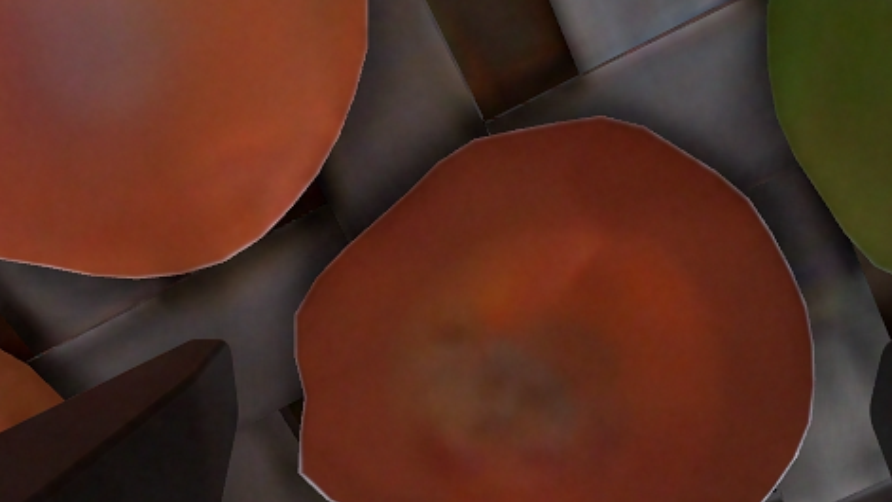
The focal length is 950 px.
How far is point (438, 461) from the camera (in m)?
0.115
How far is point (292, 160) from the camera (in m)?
0.104
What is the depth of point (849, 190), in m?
0.103
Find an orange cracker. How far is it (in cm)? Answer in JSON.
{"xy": [553, 434], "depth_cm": 11.5}
